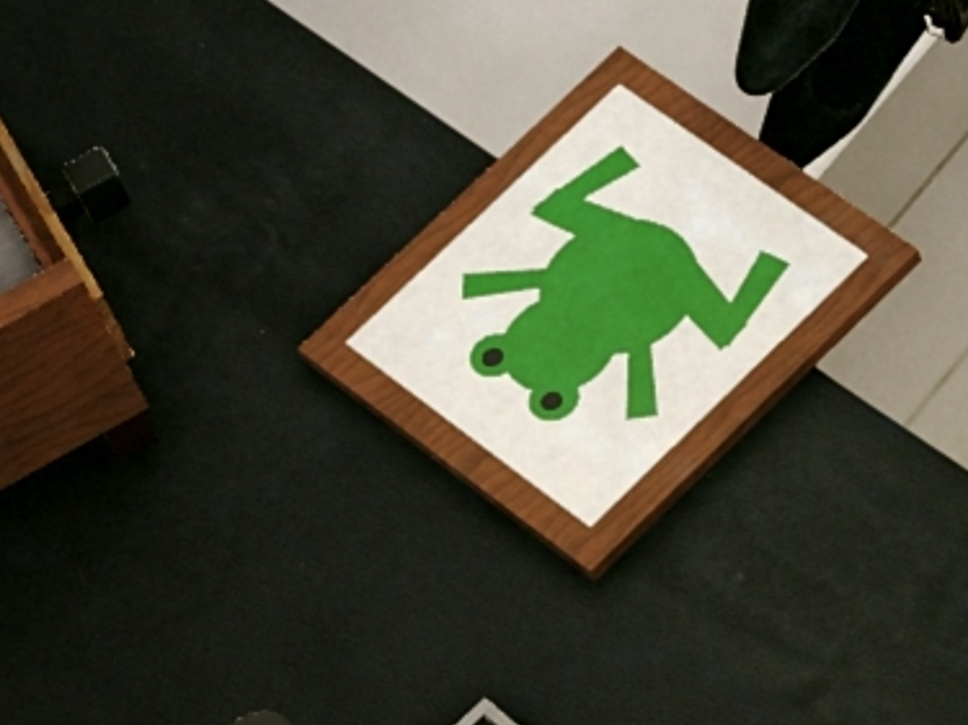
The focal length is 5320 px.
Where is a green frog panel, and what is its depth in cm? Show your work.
Location: (473, 339)
Edge pixels: (444, 467), (770, 147)
Size in the image = √((770 − 444)² + (467 − 147)²) = 457 px
Physical size ≈ 14.3 cm
Depth = focal length × physical size ÷ size in the image = 5320 × 14.3 ÷ 457 = 166.5 cm
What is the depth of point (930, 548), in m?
1.54
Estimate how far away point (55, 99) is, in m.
1.70
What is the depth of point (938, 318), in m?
2.50
